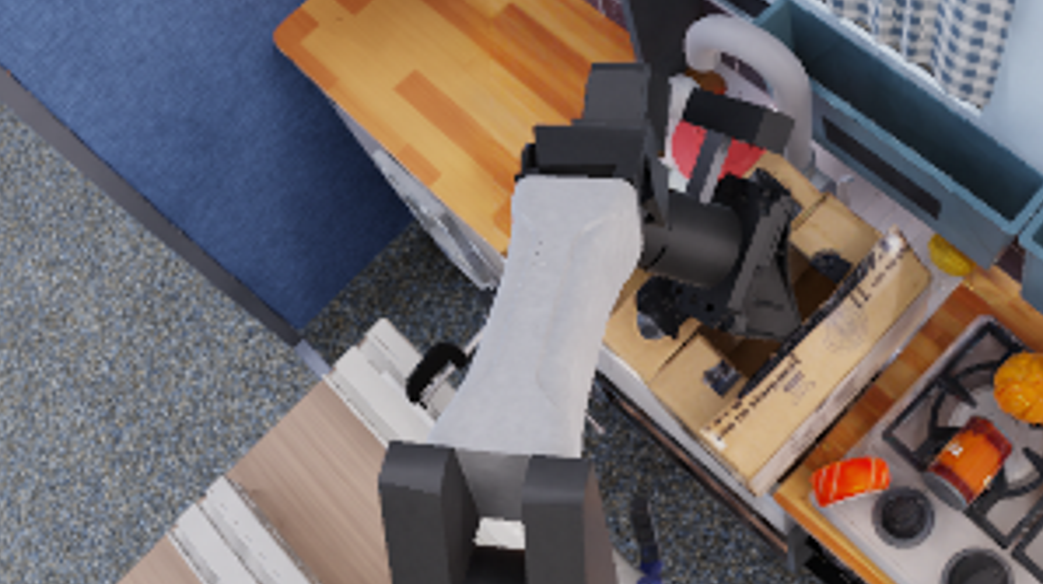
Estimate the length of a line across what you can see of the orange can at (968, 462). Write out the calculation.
Physical size ~ 7.2 cm
Endpoints: (938, 497), (999, 426)
Apparent size = sqrt((999 - 938)**2 + (497 - 426)**2) = 94 px
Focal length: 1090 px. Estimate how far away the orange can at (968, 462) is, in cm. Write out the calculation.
Distance = focal length * physical size / apparent size = 1090 * 7.2 / 94 = 83.5 cm
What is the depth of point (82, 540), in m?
1.484
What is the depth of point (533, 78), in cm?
107.3
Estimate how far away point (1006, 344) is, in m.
0.884
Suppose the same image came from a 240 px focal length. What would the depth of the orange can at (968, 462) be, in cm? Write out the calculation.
Distance = focal length * physical size / apparent size = 240 * 7.2 / 94 = 18.4 cm
